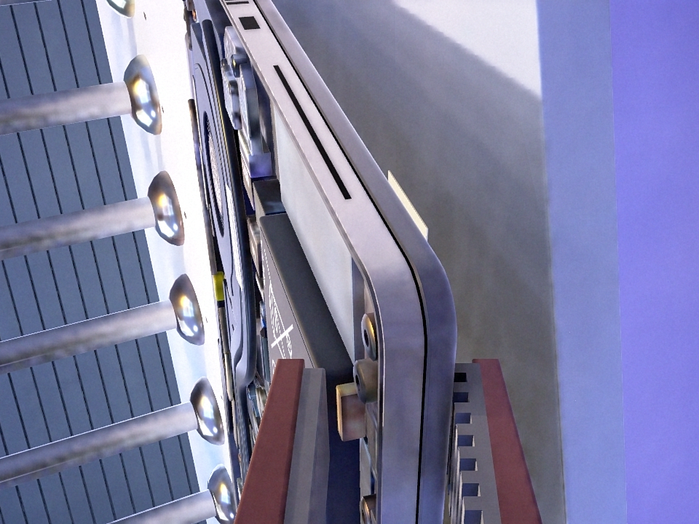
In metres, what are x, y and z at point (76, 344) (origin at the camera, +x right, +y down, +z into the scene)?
(-0.180, 0.055, 0.579)

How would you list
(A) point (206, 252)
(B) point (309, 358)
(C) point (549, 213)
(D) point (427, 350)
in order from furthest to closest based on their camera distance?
(A) point (206, 252), (C) point (549, 213), (B) point (309, 358), (D) point (427, 350)

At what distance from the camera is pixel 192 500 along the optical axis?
25.49 inches

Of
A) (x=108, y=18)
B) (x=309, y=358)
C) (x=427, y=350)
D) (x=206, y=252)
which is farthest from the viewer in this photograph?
(x=108, y=18)

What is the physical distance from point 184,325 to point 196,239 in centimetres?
8.1

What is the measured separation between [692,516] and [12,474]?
2.584 feet

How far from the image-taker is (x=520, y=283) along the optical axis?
195 mm

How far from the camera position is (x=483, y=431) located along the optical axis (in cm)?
10.9

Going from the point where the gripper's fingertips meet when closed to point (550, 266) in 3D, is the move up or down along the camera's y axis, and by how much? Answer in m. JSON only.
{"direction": "up", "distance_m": 0.021}

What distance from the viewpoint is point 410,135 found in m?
0.230

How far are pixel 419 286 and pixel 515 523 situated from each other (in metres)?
0.030

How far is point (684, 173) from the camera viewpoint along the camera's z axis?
88.8cm

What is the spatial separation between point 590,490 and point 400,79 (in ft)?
0.374

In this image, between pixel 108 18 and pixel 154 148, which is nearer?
pixel 154 148

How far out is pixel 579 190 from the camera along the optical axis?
0.180m

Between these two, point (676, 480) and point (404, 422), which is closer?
point (404, 422)

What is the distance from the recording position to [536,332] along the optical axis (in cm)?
19.4

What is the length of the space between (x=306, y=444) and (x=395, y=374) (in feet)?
0.047

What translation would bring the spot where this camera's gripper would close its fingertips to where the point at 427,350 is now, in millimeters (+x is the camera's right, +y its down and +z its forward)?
(4, -11, -19)

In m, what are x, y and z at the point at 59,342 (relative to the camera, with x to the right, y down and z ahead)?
(-0.190, 0.053, 0.575)

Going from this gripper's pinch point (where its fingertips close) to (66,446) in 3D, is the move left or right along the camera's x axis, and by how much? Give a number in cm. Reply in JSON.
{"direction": "left", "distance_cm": 19.8}

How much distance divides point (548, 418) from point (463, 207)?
5.5cm

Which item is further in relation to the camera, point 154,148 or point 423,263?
point 154,148

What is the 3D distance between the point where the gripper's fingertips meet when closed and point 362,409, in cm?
0.9

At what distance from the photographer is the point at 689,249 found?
3.006ft

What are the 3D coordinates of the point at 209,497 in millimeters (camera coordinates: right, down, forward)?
(-104, 176, 650)

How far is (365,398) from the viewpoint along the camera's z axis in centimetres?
12.3
